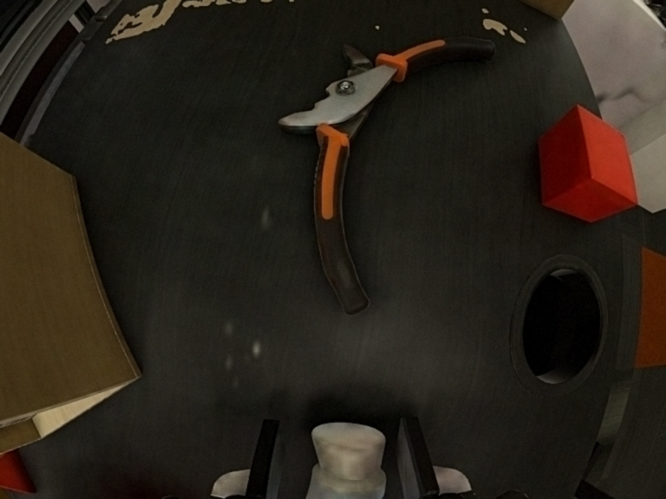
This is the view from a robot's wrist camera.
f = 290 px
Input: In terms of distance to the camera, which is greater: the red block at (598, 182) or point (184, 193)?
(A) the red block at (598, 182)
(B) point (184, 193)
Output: B
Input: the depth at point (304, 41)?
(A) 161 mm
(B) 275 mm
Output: A
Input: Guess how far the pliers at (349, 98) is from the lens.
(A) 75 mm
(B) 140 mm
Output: B
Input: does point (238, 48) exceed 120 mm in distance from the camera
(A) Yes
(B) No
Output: A
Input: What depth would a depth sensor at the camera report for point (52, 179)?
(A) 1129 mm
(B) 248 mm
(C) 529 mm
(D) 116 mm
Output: D
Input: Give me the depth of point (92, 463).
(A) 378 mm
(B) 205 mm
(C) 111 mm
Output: C
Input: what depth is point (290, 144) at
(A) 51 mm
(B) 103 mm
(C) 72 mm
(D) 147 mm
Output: D
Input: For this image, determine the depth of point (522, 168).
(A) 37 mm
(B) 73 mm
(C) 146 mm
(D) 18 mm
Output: C
